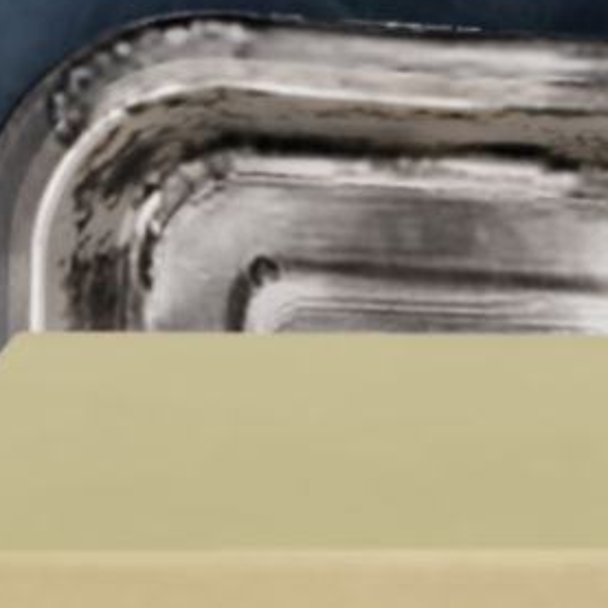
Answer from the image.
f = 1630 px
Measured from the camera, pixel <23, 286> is 9.9 inches away.
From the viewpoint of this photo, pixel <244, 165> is 10.4 inches away.
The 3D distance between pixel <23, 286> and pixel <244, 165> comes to 1.6 inches.
